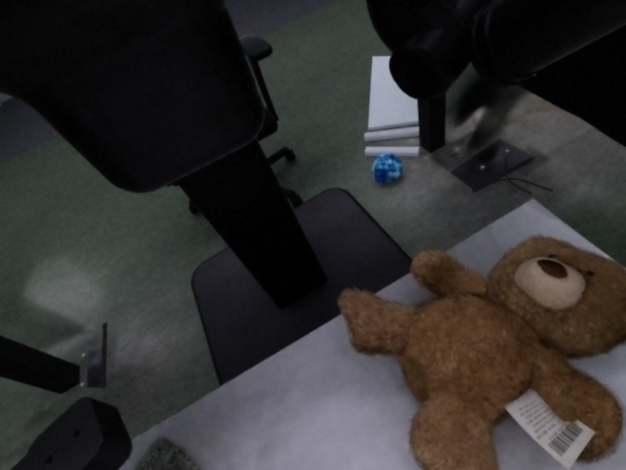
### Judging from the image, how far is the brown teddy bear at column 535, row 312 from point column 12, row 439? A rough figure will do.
176 centimetres

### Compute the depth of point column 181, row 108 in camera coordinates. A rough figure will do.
30 centimetres

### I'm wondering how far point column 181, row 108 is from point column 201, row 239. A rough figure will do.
140 centimetres

